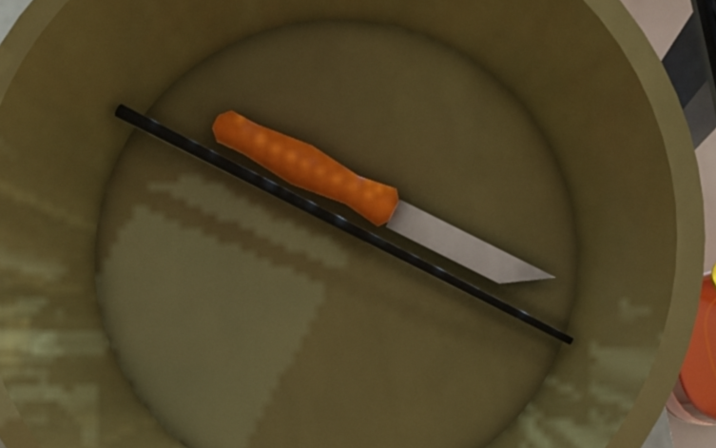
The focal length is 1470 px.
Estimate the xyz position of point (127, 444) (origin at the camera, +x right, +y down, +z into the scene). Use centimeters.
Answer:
(-11.3, 10.8, 72.6)

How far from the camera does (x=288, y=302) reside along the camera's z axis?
770 millimetres

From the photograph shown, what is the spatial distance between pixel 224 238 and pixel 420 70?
137 millimetres

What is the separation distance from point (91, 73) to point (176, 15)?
0.053 metres

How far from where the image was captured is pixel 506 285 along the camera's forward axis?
2.517ft

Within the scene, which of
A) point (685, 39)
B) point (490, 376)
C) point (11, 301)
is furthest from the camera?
point (685, 39)

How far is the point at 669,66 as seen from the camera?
3.164ft

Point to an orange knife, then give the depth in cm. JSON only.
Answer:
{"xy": [299, 170], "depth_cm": 76.2}

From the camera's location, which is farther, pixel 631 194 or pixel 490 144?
pixel 490 144

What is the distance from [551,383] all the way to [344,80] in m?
0.194

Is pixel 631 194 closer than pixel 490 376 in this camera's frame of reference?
Yes

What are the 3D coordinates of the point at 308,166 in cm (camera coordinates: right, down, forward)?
(-2.5, -2.9, 76.2)

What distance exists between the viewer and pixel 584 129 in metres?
0.741

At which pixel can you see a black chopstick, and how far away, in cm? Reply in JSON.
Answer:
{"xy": [393, 249], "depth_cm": 75.2}

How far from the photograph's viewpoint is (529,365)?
2.496 feet

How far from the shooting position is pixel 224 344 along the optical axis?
76.9cm

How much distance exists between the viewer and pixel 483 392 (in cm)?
76.0

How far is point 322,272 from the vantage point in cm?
77.2

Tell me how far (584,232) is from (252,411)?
7.72 inches
